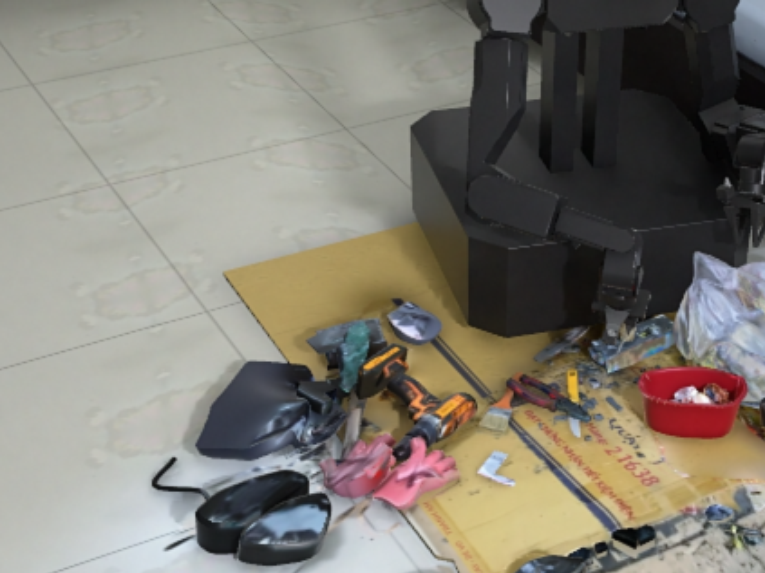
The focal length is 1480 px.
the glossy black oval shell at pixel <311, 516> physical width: 0.1 metres
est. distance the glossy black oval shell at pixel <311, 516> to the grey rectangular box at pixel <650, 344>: 0.8 metres
